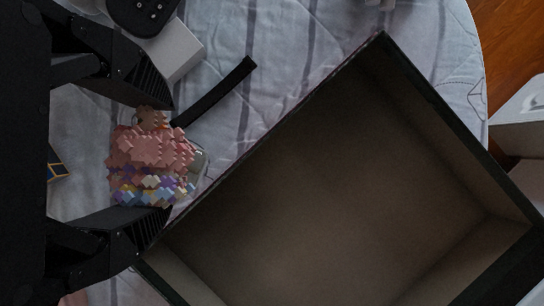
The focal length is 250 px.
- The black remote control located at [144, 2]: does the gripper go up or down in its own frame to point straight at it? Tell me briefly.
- The gripper should go up.
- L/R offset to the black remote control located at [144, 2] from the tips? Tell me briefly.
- 33 mm to the left, roughly.
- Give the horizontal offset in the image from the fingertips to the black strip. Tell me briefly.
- 37 mm to the right, roughly.
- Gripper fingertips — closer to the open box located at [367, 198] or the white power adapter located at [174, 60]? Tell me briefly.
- The white power adapter is the closer one.
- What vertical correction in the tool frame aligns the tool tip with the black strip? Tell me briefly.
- You need 75 mm up.
